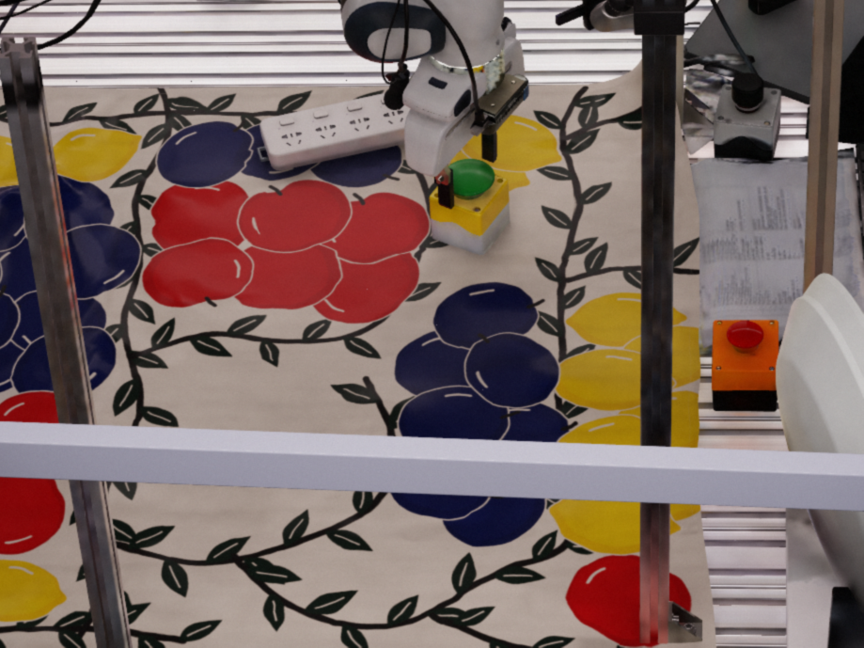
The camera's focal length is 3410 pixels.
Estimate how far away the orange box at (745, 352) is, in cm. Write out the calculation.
Real size: about 10.3 cm
Opposite edges: (745, 320), (745, 410)
Size in the image = 410 - 320 = 90 px
Depth = focal length * real size / size in the image = 3410 * 10.3 / 90 = 390.3 cm
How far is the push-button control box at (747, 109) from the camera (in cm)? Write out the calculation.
Real size: about 10.2 cm
Opposite edges: (744, 157), (750, 73)
Size in the image = sqrt((750 - 744)^2 + (157 - 73)^2) = 84 px
Depth = focal length * real size / size in the image = 3410 * 10.2 / 84 = 414.1 cm
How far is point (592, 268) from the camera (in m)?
3.930
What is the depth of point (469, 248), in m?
3.960
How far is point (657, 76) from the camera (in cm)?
301.1
